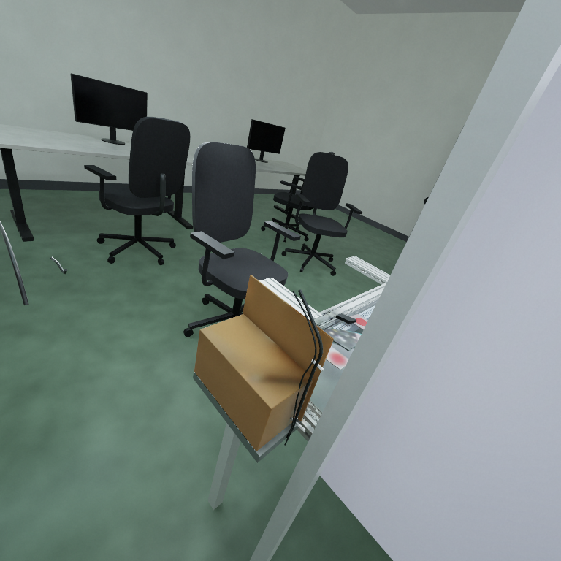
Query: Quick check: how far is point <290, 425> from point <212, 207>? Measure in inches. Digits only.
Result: 52.3
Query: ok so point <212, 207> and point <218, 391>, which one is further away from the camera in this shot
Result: point <212, 207>
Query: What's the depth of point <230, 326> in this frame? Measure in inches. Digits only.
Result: 24.5
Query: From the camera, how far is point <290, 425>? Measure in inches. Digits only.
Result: 23.4
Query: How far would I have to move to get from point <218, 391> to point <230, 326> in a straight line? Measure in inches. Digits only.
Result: 5.2
